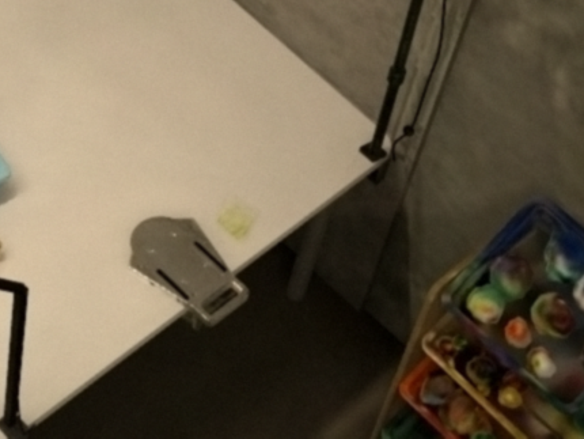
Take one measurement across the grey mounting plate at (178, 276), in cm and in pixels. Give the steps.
Real span ~ 16.2 cm
Opposite edges: (156, 290), (213, 246)
Apparent span = sqrt((213 - 156)**2 + (290 - 246)**2) = 72 px
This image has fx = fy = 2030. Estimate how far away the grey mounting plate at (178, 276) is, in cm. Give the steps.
Depth = focal length * real span / apparent span = 2030 * 16.2 / 72 = 456.8 cm
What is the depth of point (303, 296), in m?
5.105
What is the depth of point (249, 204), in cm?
446.0
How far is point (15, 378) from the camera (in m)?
3.925
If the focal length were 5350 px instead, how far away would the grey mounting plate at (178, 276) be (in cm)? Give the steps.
Depth = focal length * real span / apparent span = 5350 * 16.2 / 72 = 1203.8 cm
